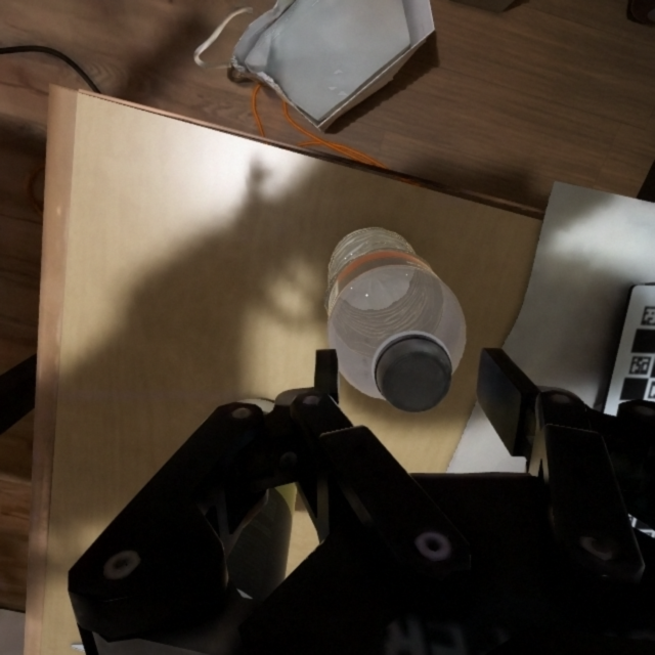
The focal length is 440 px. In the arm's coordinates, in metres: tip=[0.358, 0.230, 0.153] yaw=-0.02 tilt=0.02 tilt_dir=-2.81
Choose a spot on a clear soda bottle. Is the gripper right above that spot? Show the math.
Clear soda bottle: pixel (361, 278)
Spot straight below the gripper: (369, 268)
Gap right in the image ≈ -0.015 m
Gap up in the image ≈ 0.026 m, ignoring height (the point only appears below the landing spot because of the viewpoint)
Image right, in the arm's axes = (cos(yaw), sin(yaw)) = (cos(-0.02), sin(-0.02)) = (1.000, -0.020)
Image up, in the arm's axes = (-sin(yaw), cos(yaw)) = (0.020, 1.000)
Move = gap right × image right + gap up × image up = -0.015 × (1.000, -0.020) + 0.026 × (0.020, 1.000) = (-0.014, 0.026) m
New position = tip + move = (0.358, 0.230) + (-0.014, 0.026) = (0.344, 0.256) m
Distance to move = √((-0.014)² + 0.026²) = 0.030 m
Lined up (within 0.02 m)? 0.030 ≥ 0.02, so no
